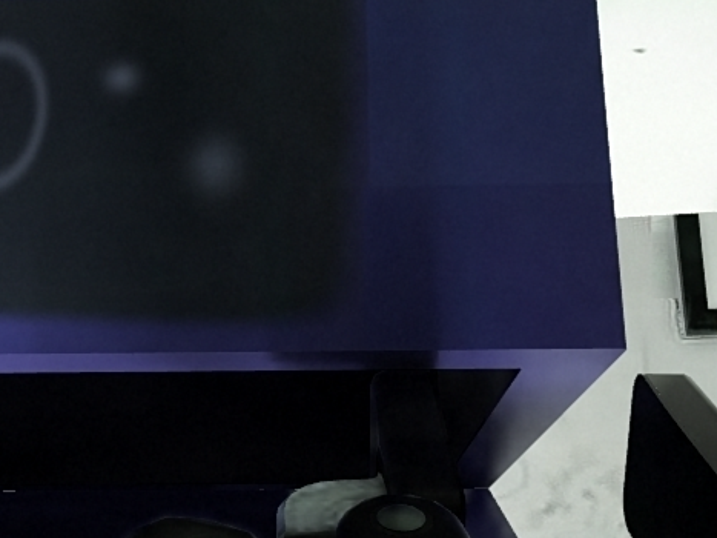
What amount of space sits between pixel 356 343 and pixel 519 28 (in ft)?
0.154

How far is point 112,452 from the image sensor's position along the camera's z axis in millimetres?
268

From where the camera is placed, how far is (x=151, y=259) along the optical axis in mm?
148

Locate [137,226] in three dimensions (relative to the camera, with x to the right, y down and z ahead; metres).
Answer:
(-0.027, -0.005, 0.150)

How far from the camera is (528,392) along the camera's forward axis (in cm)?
17.2

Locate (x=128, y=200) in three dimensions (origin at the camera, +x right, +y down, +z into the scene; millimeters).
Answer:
(-29, -9, 151)

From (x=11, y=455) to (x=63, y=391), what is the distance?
1.8 centimetres

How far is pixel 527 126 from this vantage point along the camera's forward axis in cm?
15.4

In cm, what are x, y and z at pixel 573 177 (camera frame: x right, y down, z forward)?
(2.7, -1.1, 15.3)

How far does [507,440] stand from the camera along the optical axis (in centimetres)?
21.2

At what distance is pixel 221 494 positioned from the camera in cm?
27.2

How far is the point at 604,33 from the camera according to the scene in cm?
29.0

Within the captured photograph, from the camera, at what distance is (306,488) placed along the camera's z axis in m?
0.131

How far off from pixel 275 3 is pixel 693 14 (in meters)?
0.153

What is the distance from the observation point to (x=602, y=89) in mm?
156

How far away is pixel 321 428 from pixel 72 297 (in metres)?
0.131
